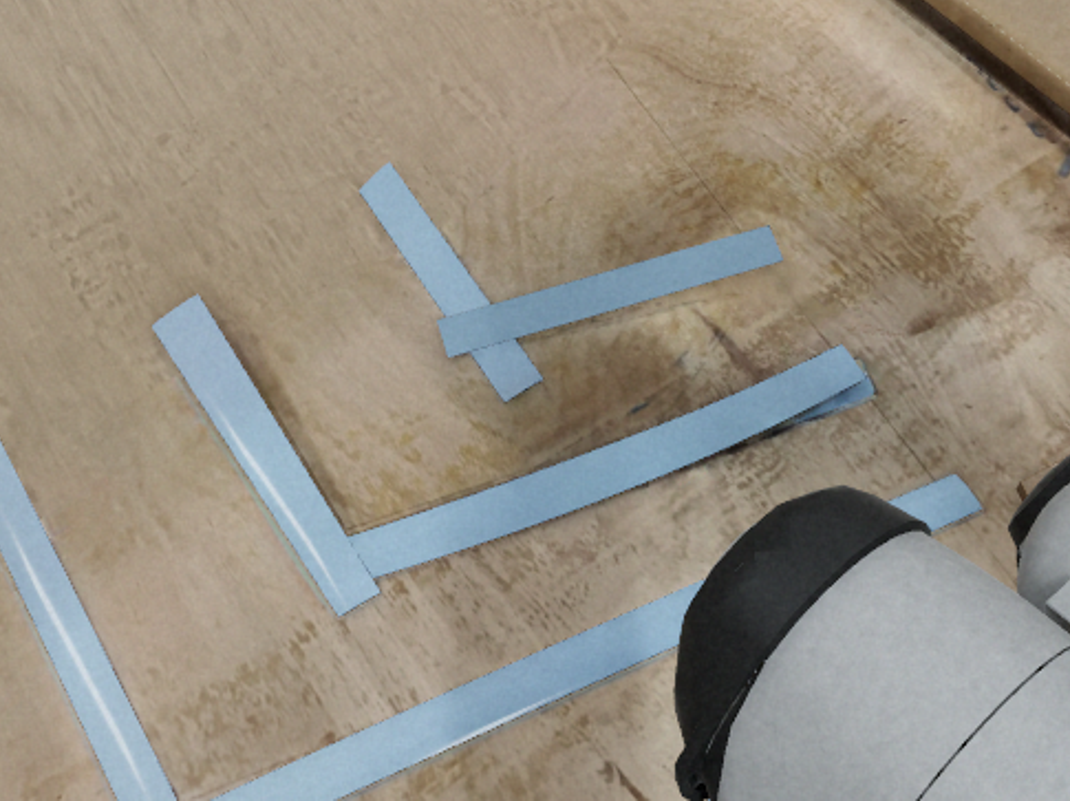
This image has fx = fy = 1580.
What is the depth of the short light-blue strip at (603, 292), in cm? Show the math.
Physical span ≈ 28.5 cm
Edges: (441, 339), (776, 243)
Span in pixels = √((776 − 441)² + (339 − 243)²) = 348 px
Depth = focal length × physical span ÷ span in pixels = 1580 × 28.5 ÷ 348 = 129.4 cm
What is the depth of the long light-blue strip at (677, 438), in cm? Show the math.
Physical span ≈ 40.8 cm
Edges: (362, 562), (859, 368)
Span in pixels = √((859 − 362)² + (562 − 368)²) = 534 px
Depth = focal length × physical span ÷ span in pixels = 1580 × 40.8 ÷ 534 = 120.7 cm
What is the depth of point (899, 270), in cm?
129.7
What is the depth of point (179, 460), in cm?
121.6
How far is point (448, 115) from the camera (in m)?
1.364
